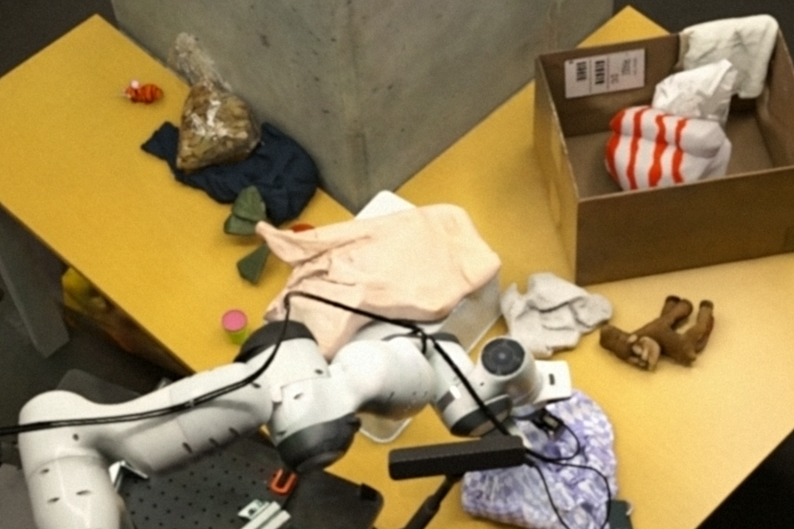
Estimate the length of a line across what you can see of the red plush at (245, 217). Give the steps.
True span ≈ 9.3 cm
Edges: (223, 230), (265, 207)
Span in the image = √((265 − 223)² + (230 − 207)²) = 48 px
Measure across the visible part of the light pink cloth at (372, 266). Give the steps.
True span ≈ 36.0 cm
Edges: (292, 273), (497, 257)
Span in the image = √((497 − 292)² + (273 − 257)²) = 206 px
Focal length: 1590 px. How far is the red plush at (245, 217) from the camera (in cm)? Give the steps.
Depth = focal length × true span ÷ span in the image = 1590 × 9.3 ÷ 48 = 308.1 cm
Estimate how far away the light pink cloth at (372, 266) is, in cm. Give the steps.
Depth = focal length × true span ÷ span in the image = 1590 × 36.0 ÷ 206 = 277.9 cm
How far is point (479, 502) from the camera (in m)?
2.753
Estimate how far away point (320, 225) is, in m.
3.098
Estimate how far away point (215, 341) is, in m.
2.956
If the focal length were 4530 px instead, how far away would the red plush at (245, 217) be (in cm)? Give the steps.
Depth = focal length × true span ÷ span in the image = 4530 × 9.3 ÷ 48 = 877.7 cm
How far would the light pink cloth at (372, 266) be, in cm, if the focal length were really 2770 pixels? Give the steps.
Depth = focal length × true span ÷ span in the image = 2770 × 36.0 ÷ 206 = 484.1 cm
